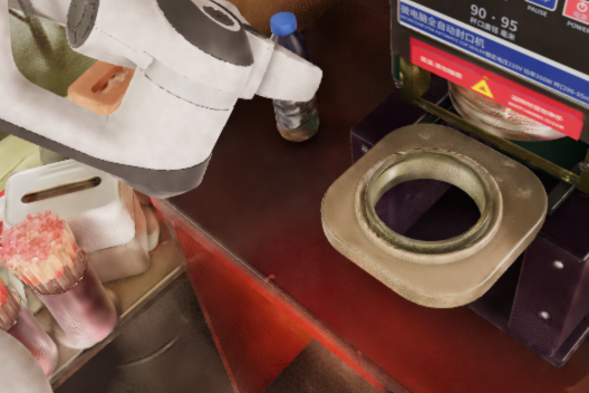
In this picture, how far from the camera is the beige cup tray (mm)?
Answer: roughly 536 millimeters
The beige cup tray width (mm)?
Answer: roughly 157 millimeters
